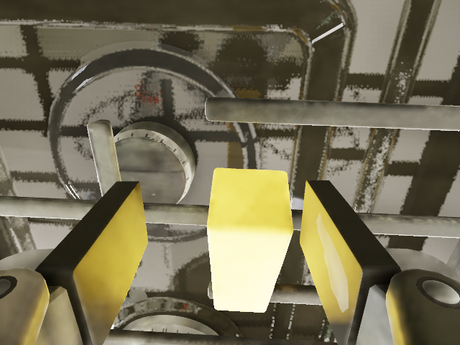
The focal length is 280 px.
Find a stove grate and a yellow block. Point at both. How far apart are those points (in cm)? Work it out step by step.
Stove grate: pixel (350, 116), depth ≈ 10.4 cm
Yellow block: pixel (252, 208), depth ≈ 8.9 cm
Gap across the image ≈ 5.0 cm
Depth gap = 10.4 - 8.9 = 1.5 cm
Distance = √(gap across the image² + depth gap²) = √(5.0² + 1.5²) = 5.2 cm
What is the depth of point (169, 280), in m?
0.237
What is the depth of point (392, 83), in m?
0.138
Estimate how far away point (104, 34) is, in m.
0.154
